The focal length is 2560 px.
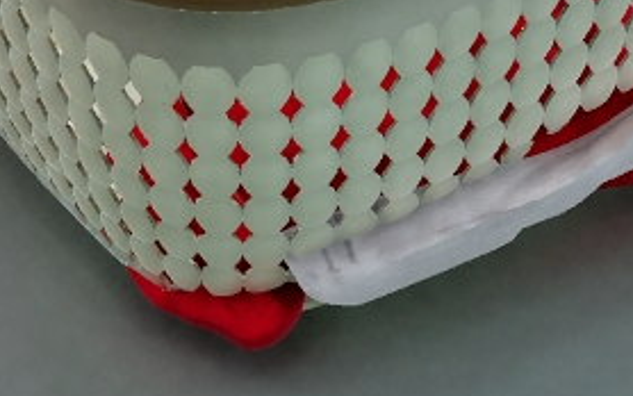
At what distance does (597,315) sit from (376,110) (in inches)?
4.45

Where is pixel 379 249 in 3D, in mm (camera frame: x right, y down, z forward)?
(16, 13, 665)

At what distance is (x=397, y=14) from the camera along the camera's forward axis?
0.606m

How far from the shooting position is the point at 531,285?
0.712m

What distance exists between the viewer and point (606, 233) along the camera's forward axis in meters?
0.725

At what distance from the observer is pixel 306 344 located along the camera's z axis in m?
0.699

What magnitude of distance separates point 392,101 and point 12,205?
0.151 metres

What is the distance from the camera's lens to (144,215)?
0.662 metres

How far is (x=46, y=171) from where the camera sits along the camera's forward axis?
2.311 ft

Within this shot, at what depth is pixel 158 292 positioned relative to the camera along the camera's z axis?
692 mm

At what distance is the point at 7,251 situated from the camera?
72.3cm

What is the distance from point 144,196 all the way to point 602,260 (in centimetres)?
14.1

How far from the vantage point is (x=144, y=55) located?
1.991ft

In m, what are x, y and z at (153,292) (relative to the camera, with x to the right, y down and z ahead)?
(-0.044, 0.025, 0.693)

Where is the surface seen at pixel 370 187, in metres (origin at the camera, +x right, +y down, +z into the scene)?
(0.014, -0.003, 0.651)

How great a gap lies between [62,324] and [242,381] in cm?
5.4
